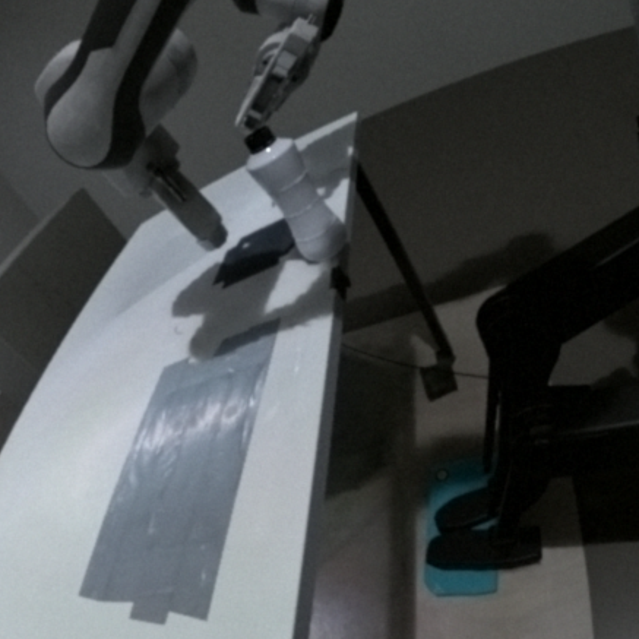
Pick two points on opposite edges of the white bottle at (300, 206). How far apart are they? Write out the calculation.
Actual size ≈ 18.2 cm
Edge pixels: (254, 130), (330, 255)
Size in the image = √((330 - 254)² + (255 - 130)²) = 146 px
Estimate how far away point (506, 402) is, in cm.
71.9
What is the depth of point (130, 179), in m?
0.478
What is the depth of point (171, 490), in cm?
44.6
